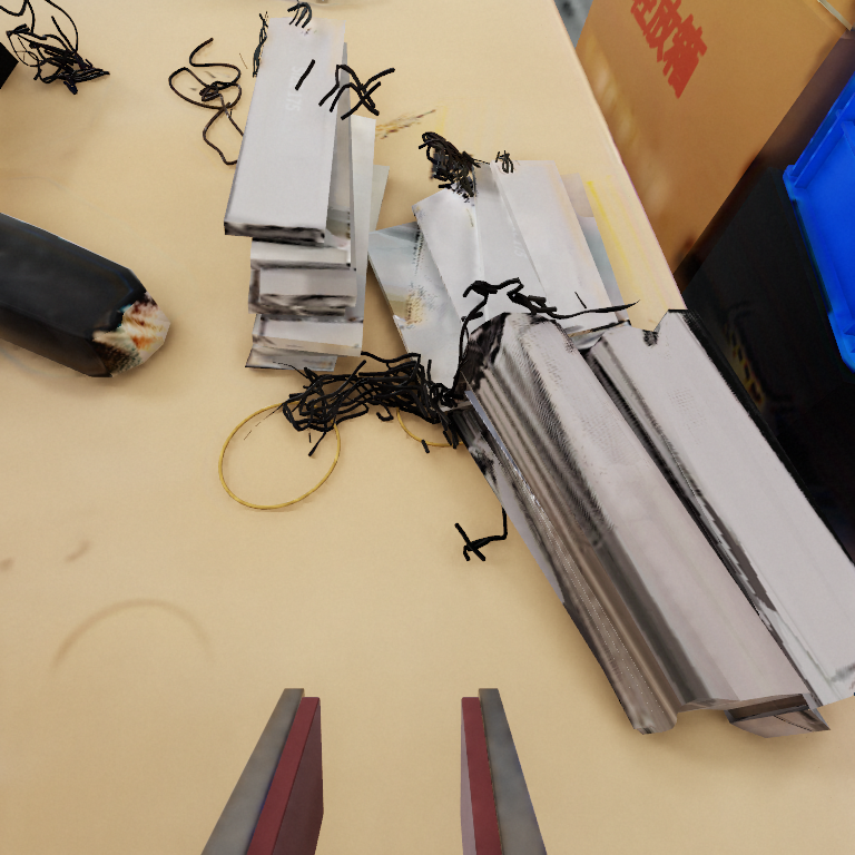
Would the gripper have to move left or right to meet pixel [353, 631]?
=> left
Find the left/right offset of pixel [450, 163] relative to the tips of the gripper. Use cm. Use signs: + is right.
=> 1.8
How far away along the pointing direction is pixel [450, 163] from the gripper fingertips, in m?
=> 0.212
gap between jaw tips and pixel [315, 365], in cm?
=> 17.4
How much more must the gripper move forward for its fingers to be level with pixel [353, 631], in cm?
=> 8.9
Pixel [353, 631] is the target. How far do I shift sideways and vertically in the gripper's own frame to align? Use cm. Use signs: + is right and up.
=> [-1.9, -2.5]
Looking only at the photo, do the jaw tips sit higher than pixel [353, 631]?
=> no
